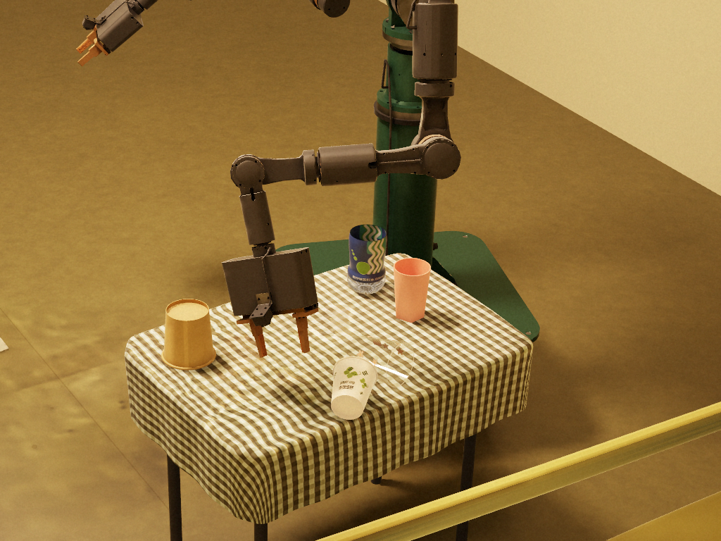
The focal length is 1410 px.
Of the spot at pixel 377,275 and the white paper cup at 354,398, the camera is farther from the spot at pixel 377,275.
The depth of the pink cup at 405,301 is 245 cm.
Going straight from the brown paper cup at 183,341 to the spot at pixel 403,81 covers 76 cm.
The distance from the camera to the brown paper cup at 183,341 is 230 cm.
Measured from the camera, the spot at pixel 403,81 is 275 cm away.
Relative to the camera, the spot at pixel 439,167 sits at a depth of 223 cm.
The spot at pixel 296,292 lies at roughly 216 cm from the camera.
